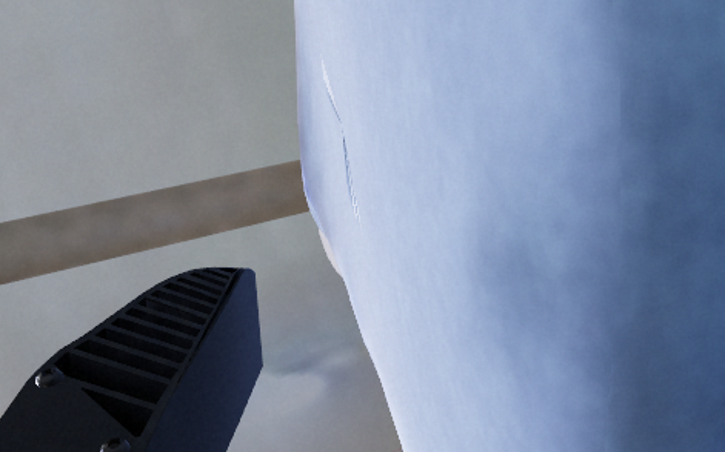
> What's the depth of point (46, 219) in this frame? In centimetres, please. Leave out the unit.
47.0
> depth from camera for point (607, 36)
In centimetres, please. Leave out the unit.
11.5
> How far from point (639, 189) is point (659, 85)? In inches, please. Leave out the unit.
0.6
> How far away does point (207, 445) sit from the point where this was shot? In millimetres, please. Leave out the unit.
155
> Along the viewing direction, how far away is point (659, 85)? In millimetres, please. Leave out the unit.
114
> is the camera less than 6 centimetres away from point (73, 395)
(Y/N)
N
